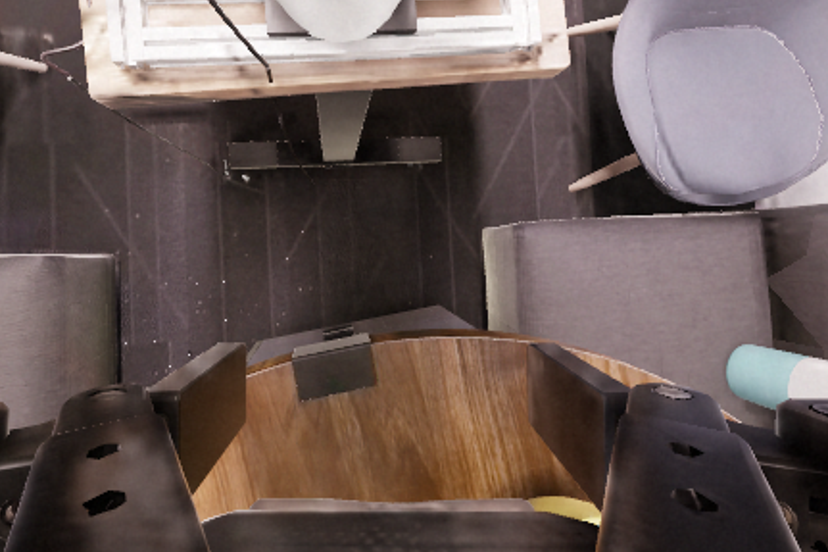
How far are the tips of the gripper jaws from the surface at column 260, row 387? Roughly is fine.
16 cm.
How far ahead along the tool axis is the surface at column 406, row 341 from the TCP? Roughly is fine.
14 cm.
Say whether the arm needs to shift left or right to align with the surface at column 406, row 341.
Right.
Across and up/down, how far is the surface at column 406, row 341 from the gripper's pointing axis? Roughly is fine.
Right 2 cm, then down 3 cm.
